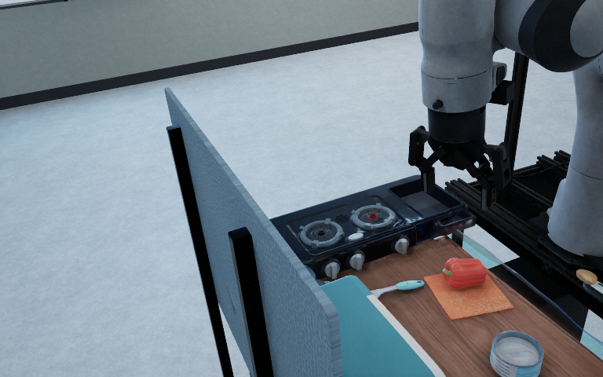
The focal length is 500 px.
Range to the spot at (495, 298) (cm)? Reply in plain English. That's 80.9 cm.
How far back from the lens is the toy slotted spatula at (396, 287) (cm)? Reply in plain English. The camera is 83.7 cm from the toy slotted spatula at (396, 287).
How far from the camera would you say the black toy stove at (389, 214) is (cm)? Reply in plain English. I'd estimate 96.9 cm.
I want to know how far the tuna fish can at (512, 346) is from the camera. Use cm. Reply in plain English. It's 69.4 cm away.
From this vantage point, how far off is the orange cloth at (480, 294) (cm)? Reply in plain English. It's roughly 81.9 cm from the lens.
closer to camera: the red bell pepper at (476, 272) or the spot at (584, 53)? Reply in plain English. The spot at (584, 53) is closer to the camera.
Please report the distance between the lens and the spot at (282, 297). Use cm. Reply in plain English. Around 49.4 cm.
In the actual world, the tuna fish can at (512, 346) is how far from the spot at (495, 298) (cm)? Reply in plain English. Roughly 12.4 cm.
